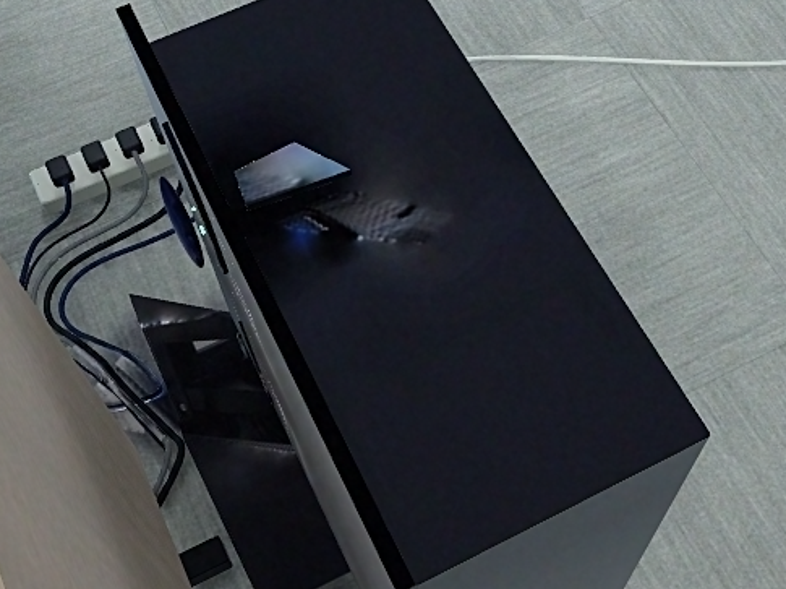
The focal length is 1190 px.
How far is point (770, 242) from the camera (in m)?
1.387
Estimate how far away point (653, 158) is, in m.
1.446
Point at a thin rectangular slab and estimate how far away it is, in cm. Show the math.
Position in the image: (281, 177)
Endpoints: (240, 187), (327, 157)
Span in the image = sqrt((327 - 240)^2 + (187 - 157)^2) = 92 px
Real span ≈ 6.2 cm
Depth = focal length * real span / span in the image = 1190 * 6.2 / 92 = 80.2 cm
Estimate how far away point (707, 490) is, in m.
1.250
